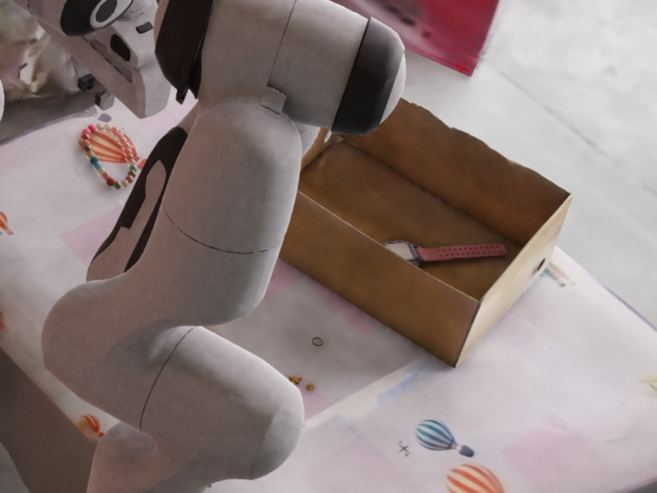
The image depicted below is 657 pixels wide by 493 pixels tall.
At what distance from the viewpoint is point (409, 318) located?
257.5 centimetres

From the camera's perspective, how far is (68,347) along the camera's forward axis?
1999 mm

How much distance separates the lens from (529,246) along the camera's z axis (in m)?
2.583

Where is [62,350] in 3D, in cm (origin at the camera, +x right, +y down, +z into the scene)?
(-23.8, 9.3, 200.3)

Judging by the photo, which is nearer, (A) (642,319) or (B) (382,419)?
(B) (382,419)

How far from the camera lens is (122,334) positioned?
1.958m

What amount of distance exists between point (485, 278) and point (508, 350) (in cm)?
11.1

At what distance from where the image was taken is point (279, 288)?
2.614 m

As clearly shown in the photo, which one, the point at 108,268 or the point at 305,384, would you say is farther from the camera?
the point at 305,384

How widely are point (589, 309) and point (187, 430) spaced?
2.776 feet

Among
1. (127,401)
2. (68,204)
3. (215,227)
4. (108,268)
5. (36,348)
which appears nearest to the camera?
(215,227)

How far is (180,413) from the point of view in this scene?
197.4cm

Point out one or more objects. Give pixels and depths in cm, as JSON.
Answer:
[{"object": "multicoloured bead bracelet", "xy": [100, 169], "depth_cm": 267.4}]

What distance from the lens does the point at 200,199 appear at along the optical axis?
185.8cm

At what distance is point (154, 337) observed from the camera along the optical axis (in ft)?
6.425

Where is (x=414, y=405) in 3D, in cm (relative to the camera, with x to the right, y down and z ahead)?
(9.7, 18.0, 252.9)

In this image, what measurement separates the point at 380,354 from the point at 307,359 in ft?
0.289

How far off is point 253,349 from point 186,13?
74.3cm
